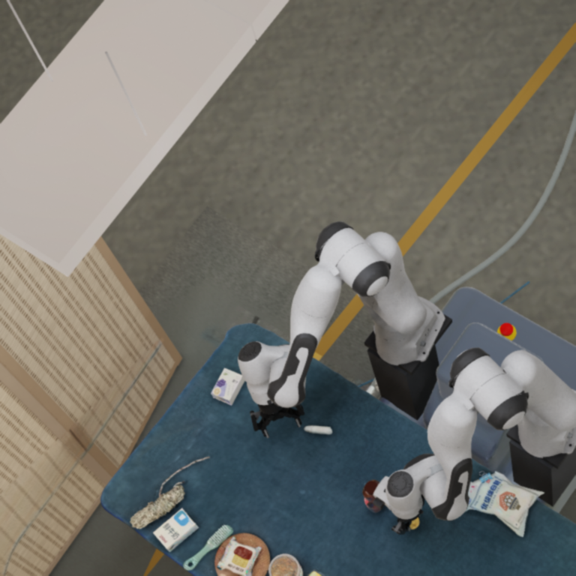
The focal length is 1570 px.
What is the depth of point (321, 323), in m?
4.015
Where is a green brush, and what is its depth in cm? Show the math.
Location: (212, 540)
Edges: (184, 568), (230, 527)
Apparent size = √((230 − 184)² + (568 − 527)²) = 62 px
Actual size ≈ 17.1 cm
Distance from the camera = focal length × actual size ÷ apparent size = 1570 × 17.1 ÷ 62 = 433.0 cm
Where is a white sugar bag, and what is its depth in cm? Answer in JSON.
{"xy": [511, 504], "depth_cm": 429.5}
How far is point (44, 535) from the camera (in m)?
5.062
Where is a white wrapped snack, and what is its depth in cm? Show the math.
Location: (234, 552)
Edges: (224, 552), (253, 563)
Apparent size = √((253 − 224)² + (563 − 552)²) = 31 px
Actual size ≈ 8.7 cm
Distance from the camera = focal length × actual size ÷ apparent size = 1570 × 8.7 ÷ 31 = 440.6 cm
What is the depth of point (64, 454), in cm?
490.9
